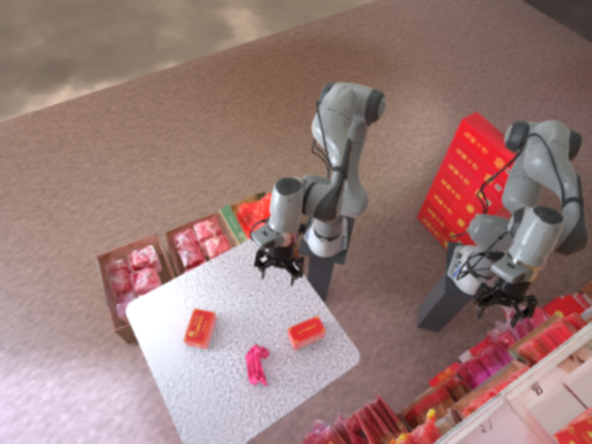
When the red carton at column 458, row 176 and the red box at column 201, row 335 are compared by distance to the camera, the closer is the red box.
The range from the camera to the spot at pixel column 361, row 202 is 1.38 m.
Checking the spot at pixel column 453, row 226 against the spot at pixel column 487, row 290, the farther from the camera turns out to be the spot at pixel column 453, row 226.
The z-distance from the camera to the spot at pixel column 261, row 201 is 2.21 m.
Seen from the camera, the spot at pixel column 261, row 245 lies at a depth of 1.09 m.
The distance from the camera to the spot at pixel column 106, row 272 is 2.19 m.
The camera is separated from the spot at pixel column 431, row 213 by 2.37 m.
